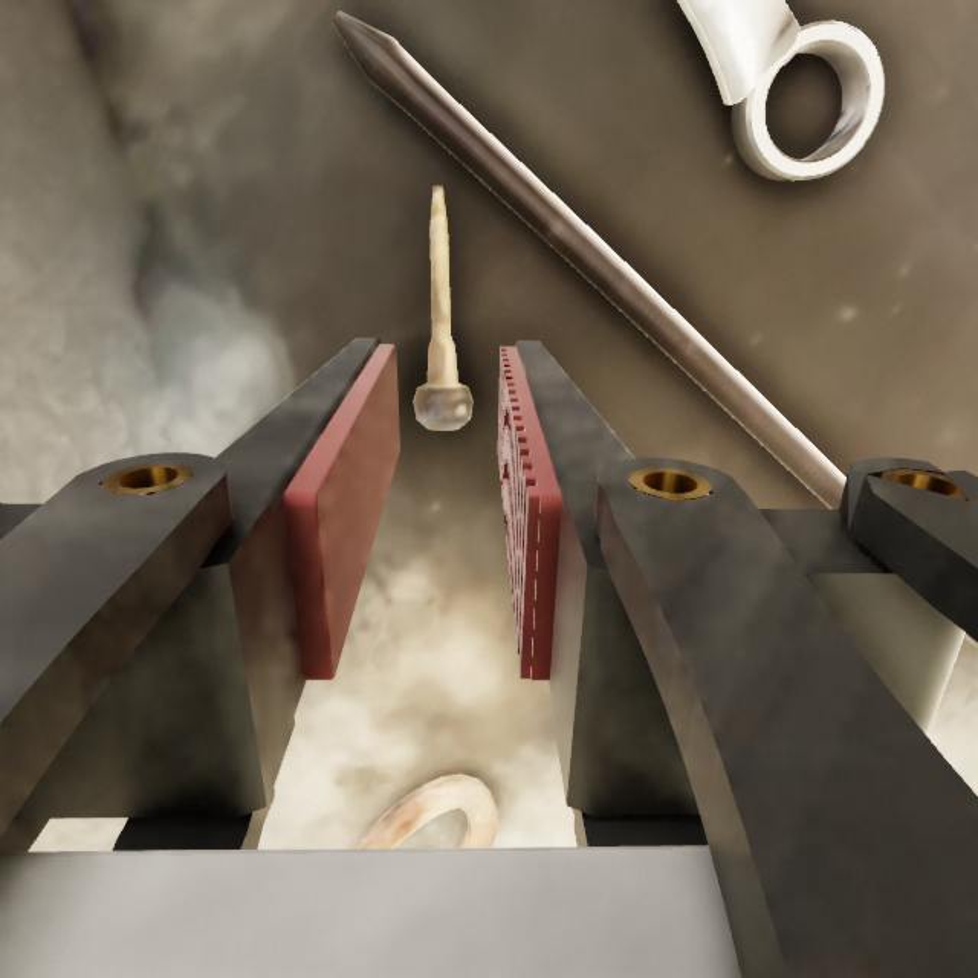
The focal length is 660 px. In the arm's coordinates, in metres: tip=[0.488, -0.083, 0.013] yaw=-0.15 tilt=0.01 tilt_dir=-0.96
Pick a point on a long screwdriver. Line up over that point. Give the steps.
Long screwdriver: pixel (772, 427)
Going straight down, the gripper lands at: (450, 379)
Offset right in the picture ≈ 0.069 m
Offset up in the picture ≈ -0.009 m
Picture right, in the arm's axes = (cos(yaw), sin(yaw)) = (cos(-0.15), sin(-0.15)) = (0.989, -0.149)
Picture up, in the arm's axes = (-sin(yaw), cos(yaw)) = (0.149, 0.989)
Move = offset right × picture right + offset up × picture up = 0.069 × (0.989, -0.149) + (-0.009) × (0.149, 0.989) = (0.067, -0.019) m
Goal = tip + move = (0.488, -0.083) + (0.067, -0.019) = (0.555, -0.102) m
Length of the move = √(0.067² + (-0.019)²) = 0.070 m
Lined up already (within 0.02 m)? 0.070 ≥ 0.02, so no
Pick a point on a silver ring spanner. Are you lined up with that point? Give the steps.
Silver ring spanner: pixel (743, 57)
Going straight down, the gripper lands at: (450, 379)
Offset right in the picture ≈ 0.052 m
Offset up in the picture ≈ 0.059 m
Picture right, in the arm's axes = (cos(yaw), sin(yaw)) = (cos(-0.15), sin(-0.15)) = (0.989, -0.149)
Picture up, in the arm's axes = (-sin(yaw), cos(yaw)) = (0.149, 0.989)
Move = offset right × picture right + offset up × picture up = 0.052 × (0.989, -0.149) + 0.059 × (0.149, 0.989) = (0.060, 0.051) m
Goal = tip + move = (0.488, -0.083) + (0.060, 0.051) = (0.548, -0.032) m
Length of the move = √(0.060² + 0.051²) = 0.079 m
Lined up (within 0.02 m)? 0.079 ≥ 0.02, so no
